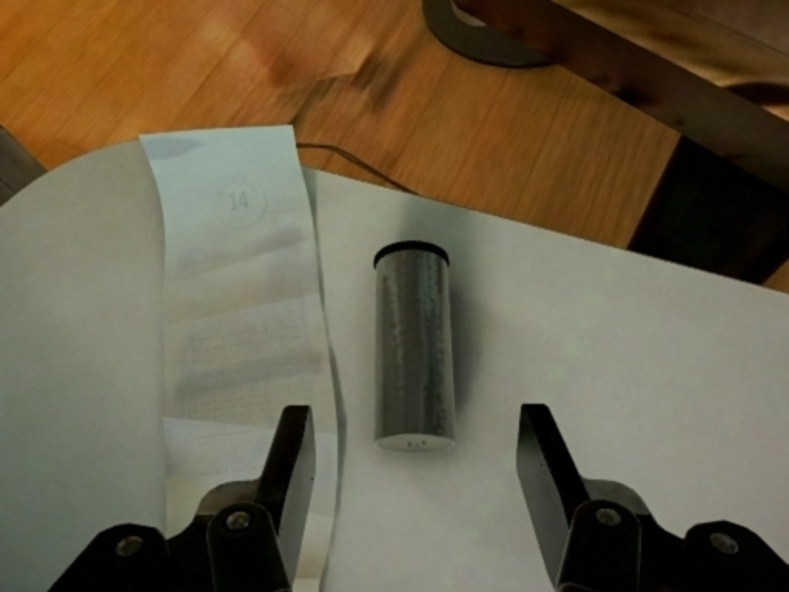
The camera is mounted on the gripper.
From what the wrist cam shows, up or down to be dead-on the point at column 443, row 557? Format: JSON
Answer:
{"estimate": "down"}
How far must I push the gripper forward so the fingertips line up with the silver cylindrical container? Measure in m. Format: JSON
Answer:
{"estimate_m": 0.077}
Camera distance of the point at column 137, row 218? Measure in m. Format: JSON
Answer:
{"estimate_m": 0.311}
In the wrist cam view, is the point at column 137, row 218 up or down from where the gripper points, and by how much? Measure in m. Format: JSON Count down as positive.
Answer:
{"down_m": -0.011}
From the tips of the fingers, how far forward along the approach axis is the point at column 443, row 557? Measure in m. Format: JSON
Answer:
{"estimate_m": 0.031}
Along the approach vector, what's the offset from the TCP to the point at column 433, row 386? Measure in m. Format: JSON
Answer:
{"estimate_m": 0.056}
